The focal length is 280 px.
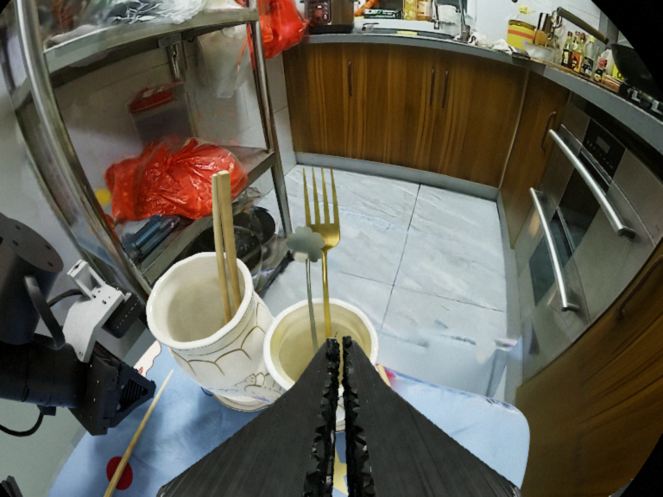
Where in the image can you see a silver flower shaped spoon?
(311,247)

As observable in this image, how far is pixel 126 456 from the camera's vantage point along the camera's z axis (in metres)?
0.193

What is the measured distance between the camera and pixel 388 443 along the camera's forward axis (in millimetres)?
37

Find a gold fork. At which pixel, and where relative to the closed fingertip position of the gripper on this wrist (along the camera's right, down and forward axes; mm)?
(334, 238), offset (-1, -45, 119)

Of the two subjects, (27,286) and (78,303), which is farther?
(78,303)

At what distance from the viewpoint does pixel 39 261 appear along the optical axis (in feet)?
0.322

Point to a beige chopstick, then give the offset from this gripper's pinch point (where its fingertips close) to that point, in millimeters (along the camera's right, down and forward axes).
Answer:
[135, 436], offset (-228, 179, 119)

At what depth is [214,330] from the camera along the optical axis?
0.269 m

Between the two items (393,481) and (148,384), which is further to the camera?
(148,384)

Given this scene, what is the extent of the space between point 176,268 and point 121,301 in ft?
0.190

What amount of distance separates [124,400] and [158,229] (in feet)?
1.431

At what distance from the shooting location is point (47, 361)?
114 millimetres

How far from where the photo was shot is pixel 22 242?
0.092 m

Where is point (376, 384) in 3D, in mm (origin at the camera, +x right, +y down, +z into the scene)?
(10, 31, 58)

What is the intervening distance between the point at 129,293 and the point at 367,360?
217 mm

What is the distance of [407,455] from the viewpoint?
0.033 metres

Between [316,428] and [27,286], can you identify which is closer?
[316,428]

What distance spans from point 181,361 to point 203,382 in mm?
26

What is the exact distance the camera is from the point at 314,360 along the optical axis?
0.074m

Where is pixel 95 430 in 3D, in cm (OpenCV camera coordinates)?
(-18.1, 13.9, 12.7)
